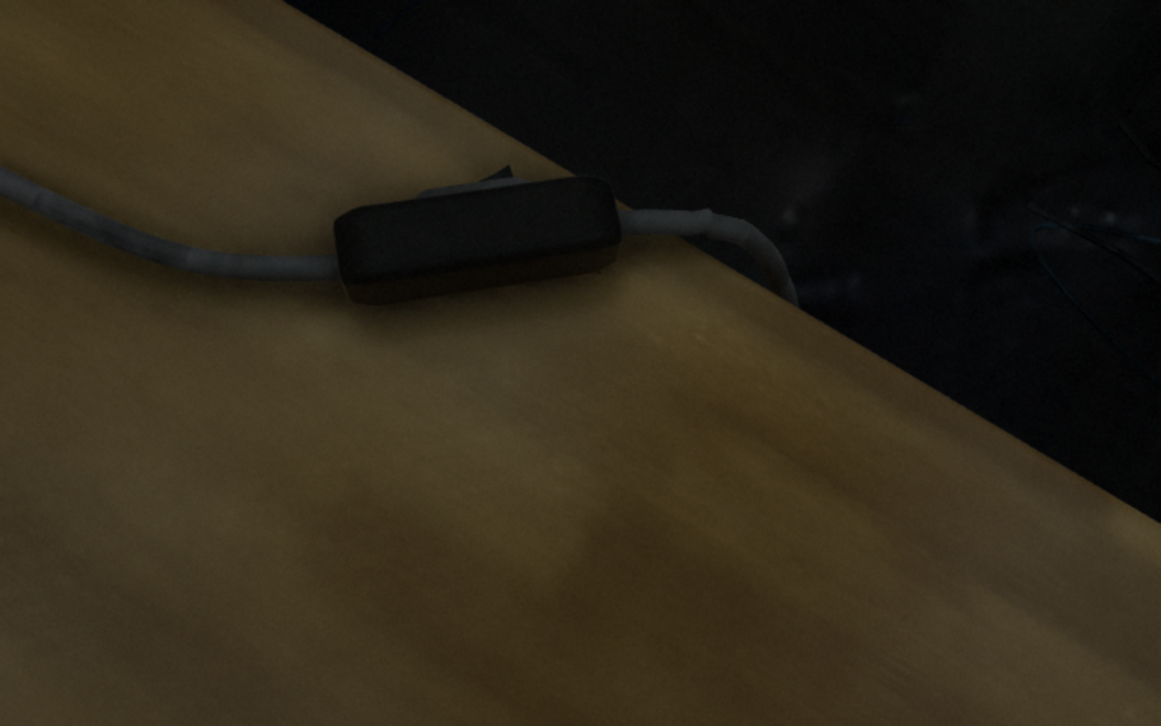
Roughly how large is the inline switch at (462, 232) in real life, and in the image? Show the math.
Actual size: about 6.3 cm
Edge pixels: (335, 252), (616, 209)
Size in pixels = sqrt((616 - 335)^2 + (252 - 209)^2) = 284 px
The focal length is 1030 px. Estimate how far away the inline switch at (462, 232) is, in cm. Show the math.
Depth = focal length * actual size / size in pixels = 1030 * 6.3 / 284 = 22.8 cm
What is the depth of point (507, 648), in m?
0.224
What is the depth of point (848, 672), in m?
0.228
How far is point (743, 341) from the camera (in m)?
0.248
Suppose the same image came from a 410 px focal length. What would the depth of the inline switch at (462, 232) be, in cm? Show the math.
Depth = focal length * actual size / size in pixels = 410 * 6.3 / 284 = 9.1 cm
